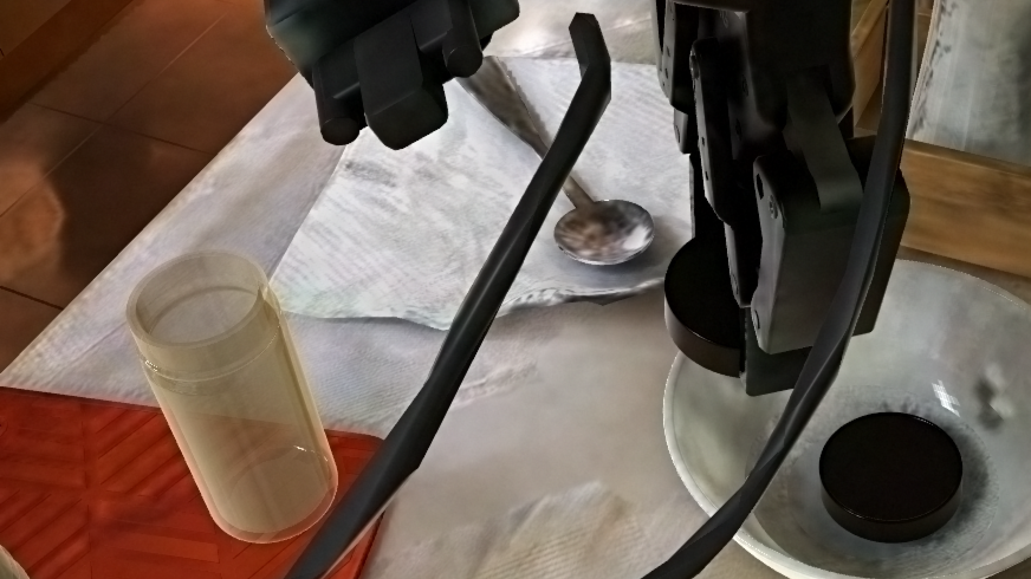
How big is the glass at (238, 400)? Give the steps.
Real span ≈ 10.8 cm
Edges: (176, 256), (297, 534)
Apparent span = sqrt((297 - 176)^2 + (534 - 256)^2) = 303 px
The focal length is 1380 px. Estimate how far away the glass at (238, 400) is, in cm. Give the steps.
Distance = focal length * real span / apparent span = 1380 * 10.8 / 303 = 49.2 cm
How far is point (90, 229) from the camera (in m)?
2.035
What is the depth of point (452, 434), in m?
0.530
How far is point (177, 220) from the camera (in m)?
0.626
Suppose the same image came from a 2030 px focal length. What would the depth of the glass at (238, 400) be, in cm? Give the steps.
Distance = focal length * real span / apparent span = 2030 * 10.8 / 303 = 72.4 cm
